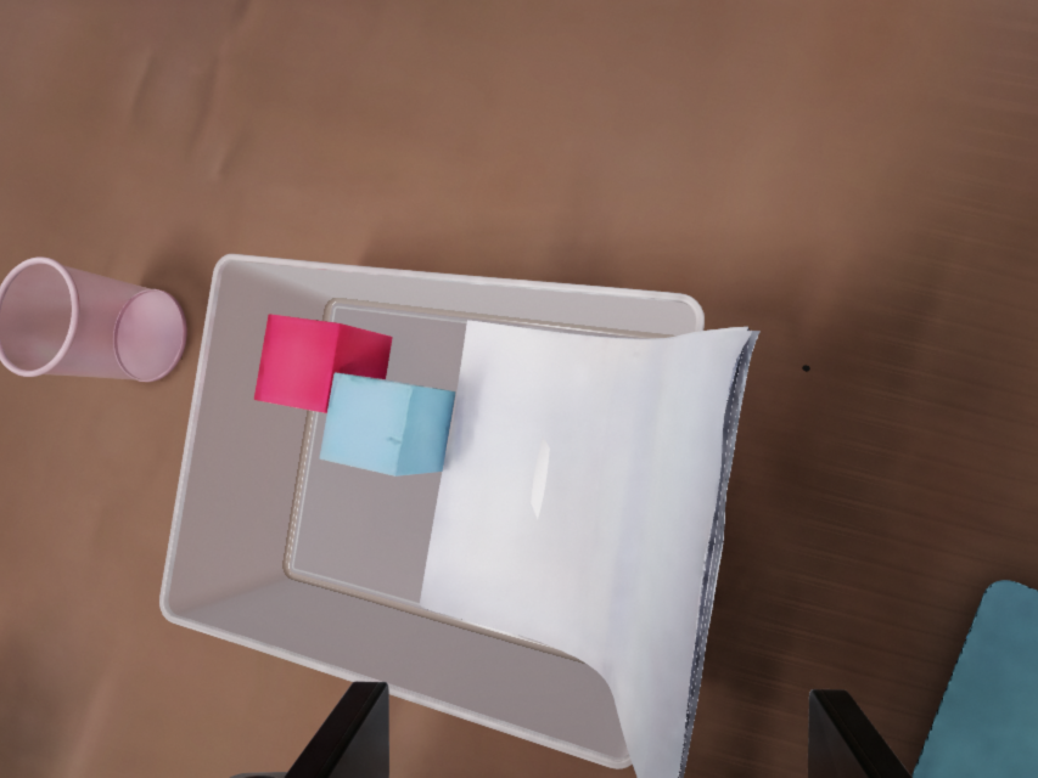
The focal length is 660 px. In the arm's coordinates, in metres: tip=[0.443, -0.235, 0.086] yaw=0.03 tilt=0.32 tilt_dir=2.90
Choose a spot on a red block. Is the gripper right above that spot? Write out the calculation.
Red block: pixel (326, 351)
Going straight down, the gripper lands at: (689, 576)
Offset right in the image ≈ -0.255 m
Offset up in the image ≈ 0.119 m
Image right, in the arm's axes = (cos(yaw), sin(yaw)) = (cos(0.03), sin(0.03)) = (1.000, 0.030)
Image up, in the arm's axes = (-sin(yaw), cos(yaw)) = (-0.030, 1.000)
Move = offset right × image right + offset up × image up = -0.255 × (1.000, 0.030) + 0.119 × (-0.030, 1.000) = (-0.259, 0.111) m
Target = tip + move = (0.443, -0.235) + (-0.259, 0.111) = (0.184, -0.124) m
Distance to move = √((-0.259)² + 0.111²) = 0.282 m
Lined up (within 0.02 m)? 0.282 ≥ 0.02, so no
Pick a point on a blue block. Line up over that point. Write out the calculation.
Blue block: pixel (409, 419)
Going straight down, the gripper lands at: (689, 576)
Offset right in the image ≈ -0.193 m
Offset up in the image ≈ 0.072 m
Image right, in the arm's axes = (cos(yaw), sin(yaw)) = (cos(0.03), sin(0.03)) = (1.000, 0.030)
Image up, in the arm's axes = (-sin(yaw), cos(yaw)) = (-0.030, 1.000)
Move = offset right × image right + offset up × image up = -0.193 × (1.000, 0.030) + 0.072 × (-0.030, 1.000) = (-0.195, 0.066) m
Target = tip + move = (0.443, -0.235) + (-0.195, 0.066) = (0.248, -0.169) m
Distance to move = √((-0.195)² + 0.066²) = 0.206 m
Lined up before the move (within 0.02 m)? 0.206 ≥ 0.02, so no
